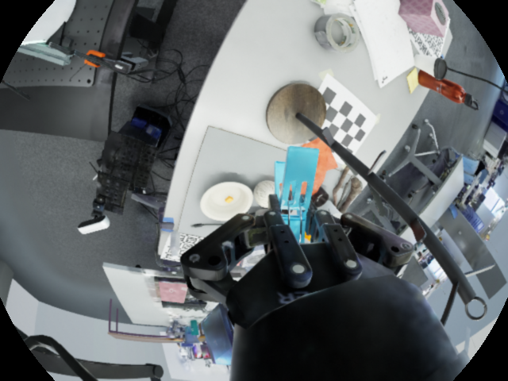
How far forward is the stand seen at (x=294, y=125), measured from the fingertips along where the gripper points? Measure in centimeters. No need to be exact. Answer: 34
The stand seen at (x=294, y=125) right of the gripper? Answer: yep
